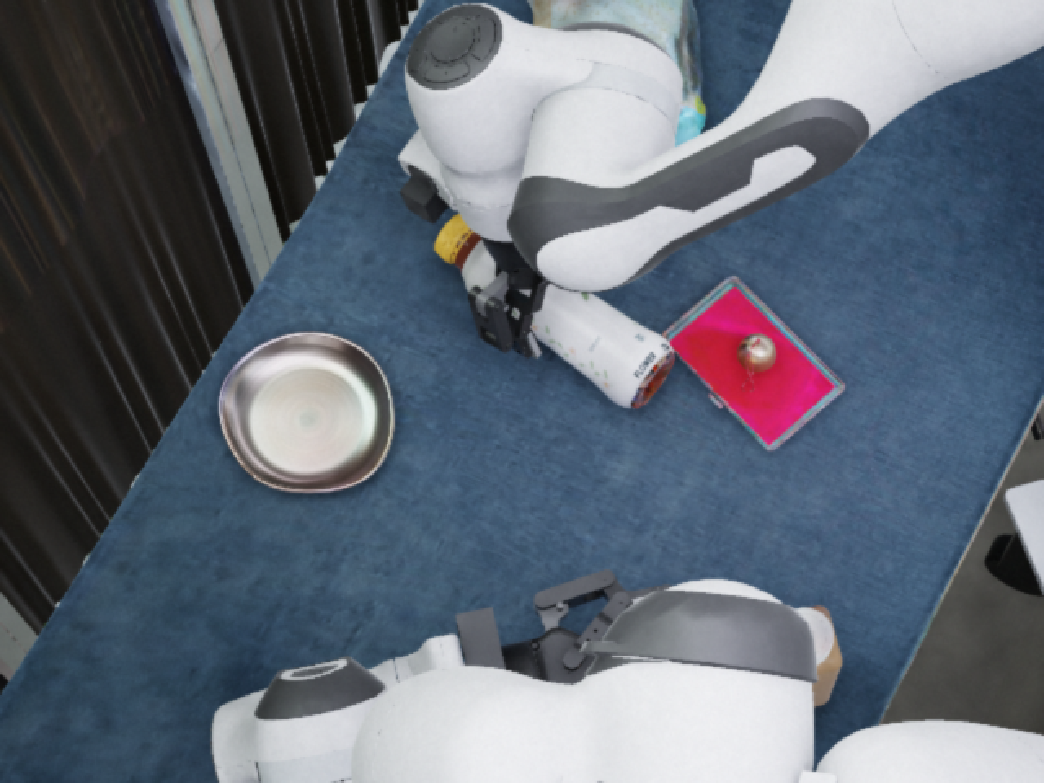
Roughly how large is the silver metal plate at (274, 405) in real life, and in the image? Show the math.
True size ≈ 13.8 cm
Edges: (218, 411), (394, 411)
Size in the image = 394 − 218 = 176 px
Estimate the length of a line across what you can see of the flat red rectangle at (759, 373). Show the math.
True size ≈ 13.0 cm
Edges: (692, 306), (807, 421)
Size in the image = √((807 − 692)² + (421 − 306)²) = 163 px
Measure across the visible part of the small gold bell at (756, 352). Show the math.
True size ≈ 3.1 cm
Edges: (744, 338), (769, 368)
Size in the image = √((769 − 744)² + (368 − 338)²) = 39 px
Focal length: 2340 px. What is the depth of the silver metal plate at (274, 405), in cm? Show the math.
Depth = focal length × true size / size in the image = 2340 × 13.8 / 176 = 183.5 cm
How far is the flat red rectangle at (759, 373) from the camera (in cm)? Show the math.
Depth = focal length × true size / size in the image = 2340 × 13.0 / 163 = 186.6 cm
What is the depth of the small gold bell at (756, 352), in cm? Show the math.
Depth = focal length × true size / size in the image = 2340 × 3.1 / 39 = 186.0 cm
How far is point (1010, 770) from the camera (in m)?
1.175
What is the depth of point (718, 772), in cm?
114.8
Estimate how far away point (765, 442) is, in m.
1.812
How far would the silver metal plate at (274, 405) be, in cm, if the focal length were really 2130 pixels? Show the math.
Depth = focal length × true size / size in the image = 2130 × 13.8 / 176 = 167.0 cm
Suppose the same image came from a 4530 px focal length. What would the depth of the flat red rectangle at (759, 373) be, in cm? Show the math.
Depth = focal length × true size / size in the image = 4530 × 13.0 / 163 = 361.3 cm
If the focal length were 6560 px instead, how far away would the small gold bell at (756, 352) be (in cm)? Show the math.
Depth = focal length × true size / size in the image = 6560 × 3.1 / 39 = 521.4 cm
